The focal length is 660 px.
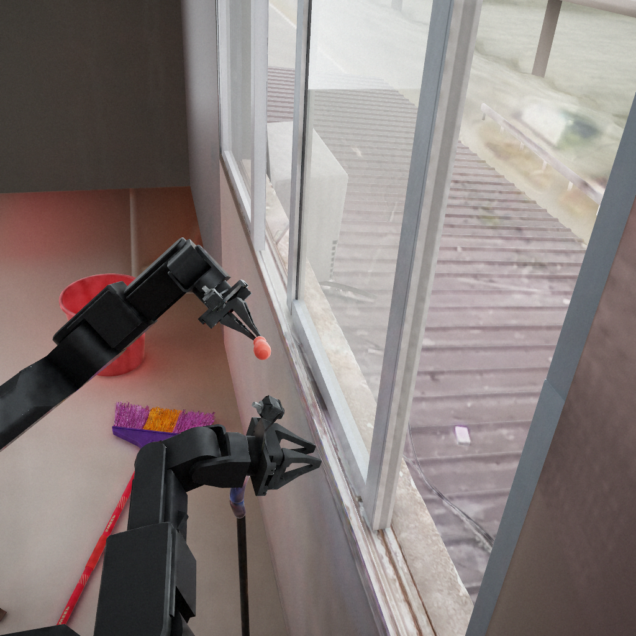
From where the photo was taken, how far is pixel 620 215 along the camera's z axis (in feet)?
1.200

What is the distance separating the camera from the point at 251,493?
6.921ft

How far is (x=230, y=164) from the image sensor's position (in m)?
2.144

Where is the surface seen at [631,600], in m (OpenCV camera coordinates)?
(0.180, 0.161, 0.378)

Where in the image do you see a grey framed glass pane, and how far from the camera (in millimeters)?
[261,90], 1524 millimeters

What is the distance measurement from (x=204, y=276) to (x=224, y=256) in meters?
1.331

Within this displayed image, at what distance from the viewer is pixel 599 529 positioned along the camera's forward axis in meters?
0.402

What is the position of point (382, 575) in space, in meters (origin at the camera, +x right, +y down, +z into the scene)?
(0.094, 0.374, 0.960)

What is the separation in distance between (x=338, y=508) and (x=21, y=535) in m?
1.290

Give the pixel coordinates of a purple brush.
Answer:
[138,433]

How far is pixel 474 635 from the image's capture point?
1.959ft

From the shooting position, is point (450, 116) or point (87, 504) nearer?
point (450, 116)

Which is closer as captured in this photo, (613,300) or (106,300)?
(613,300)

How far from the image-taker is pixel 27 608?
1739 mm

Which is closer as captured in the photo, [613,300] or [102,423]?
[613,300]

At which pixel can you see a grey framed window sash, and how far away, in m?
(384,192), 0.880 m

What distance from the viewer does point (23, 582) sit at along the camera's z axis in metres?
1.802

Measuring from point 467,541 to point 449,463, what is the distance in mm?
430

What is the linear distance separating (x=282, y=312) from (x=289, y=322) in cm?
3.1

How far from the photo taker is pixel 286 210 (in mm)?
2929
